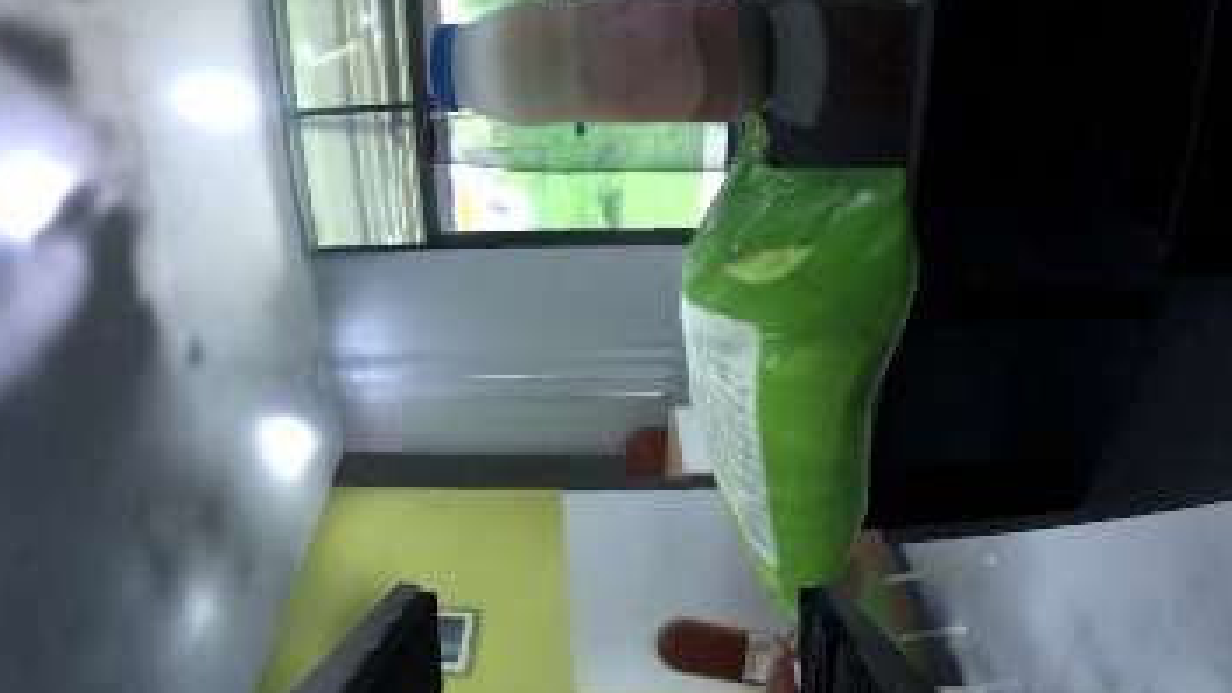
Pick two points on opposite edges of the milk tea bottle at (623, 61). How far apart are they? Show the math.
Real span ≈ 15.2 cm
Edges: (451, 67), (776, 56)
Span in the image = √((776 − 451)² + (67 − 56)²) = 325 px
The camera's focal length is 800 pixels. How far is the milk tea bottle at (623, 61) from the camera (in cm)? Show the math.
Distance = focal length × real span / span in the image = 800 × 15.2 / 325 = 37.4 cm
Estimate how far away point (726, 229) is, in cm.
19.5
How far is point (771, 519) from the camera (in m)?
0.20
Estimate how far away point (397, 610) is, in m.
0.11
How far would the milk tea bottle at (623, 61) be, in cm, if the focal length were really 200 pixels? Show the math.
Distance = focal length × real span / span in the image = 200 × 15.2 / 325 = 9.4 cm
